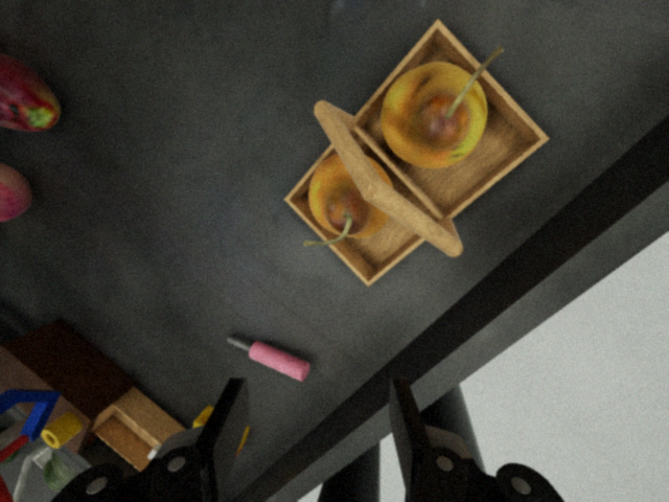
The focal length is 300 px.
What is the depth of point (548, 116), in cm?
23.6
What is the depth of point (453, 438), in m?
0.10
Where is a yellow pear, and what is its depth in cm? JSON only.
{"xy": [450, 118], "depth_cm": 17.4}
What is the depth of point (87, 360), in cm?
47.4
